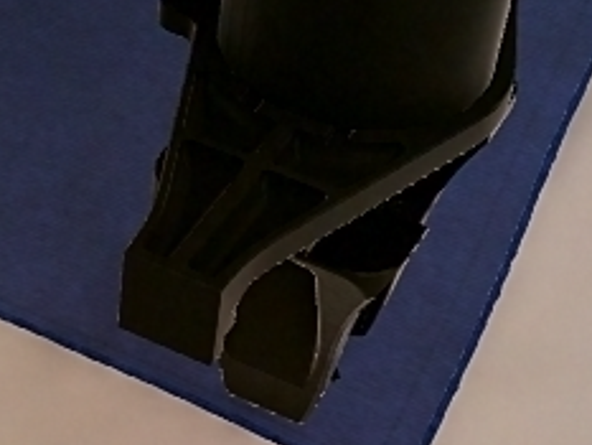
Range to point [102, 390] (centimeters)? 48.4
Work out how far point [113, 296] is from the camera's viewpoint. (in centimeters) 50.3
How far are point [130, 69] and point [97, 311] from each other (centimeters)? 8.8
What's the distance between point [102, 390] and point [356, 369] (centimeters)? 6.5
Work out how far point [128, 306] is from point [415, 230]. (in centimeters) 7.1
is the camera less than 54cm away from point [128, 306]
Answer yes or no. Yes
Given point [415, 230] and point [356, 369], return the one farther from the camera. point [356, 369]
